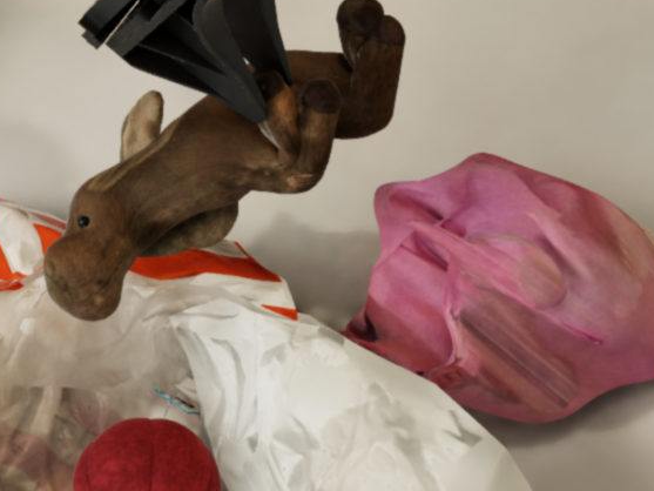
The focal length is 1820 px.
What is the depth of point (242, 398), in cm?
98.8
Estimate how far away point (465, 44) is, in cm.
118.5
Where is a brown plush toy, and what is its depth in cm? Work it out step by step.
Location: (180, 172)
Endpoints: (43, 257), (403, 30)
Apparent size = √((403 - 43)² + (257 - 30)²) = 426 px
True size ≈ 21.6 cm
Distance from the camera = focal length · true size / apparent size = 1820 · 21.6 / 426 = 92.3 cm
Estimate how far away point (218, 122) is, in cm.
91.7
